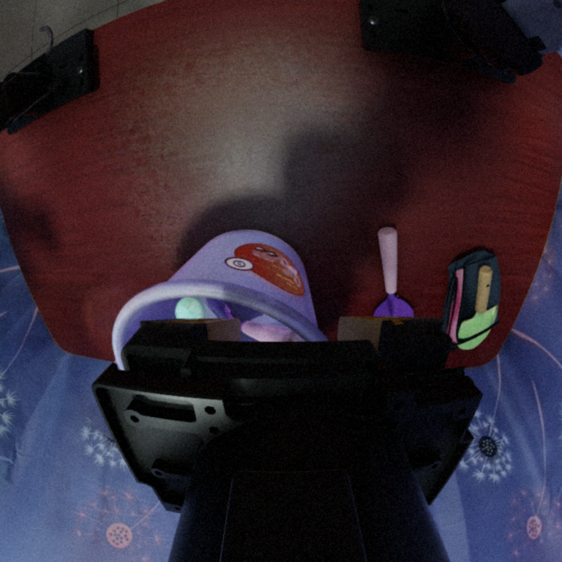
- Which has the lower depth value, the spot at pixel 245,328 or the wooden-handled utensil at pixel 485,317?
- the spot at pixel 245,328
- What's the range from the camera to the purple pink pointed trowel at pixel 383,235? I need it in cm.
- 30.2 centimeters
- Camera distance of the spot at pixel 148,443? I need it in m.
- 0.060 meters
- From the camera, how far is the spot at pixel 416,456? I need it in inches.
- 2.5 inches
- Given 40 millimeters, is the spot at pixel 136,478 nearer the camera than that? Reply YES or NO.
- NO
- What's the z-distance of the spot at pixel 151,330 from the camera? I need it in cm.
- 7.4 centimeters
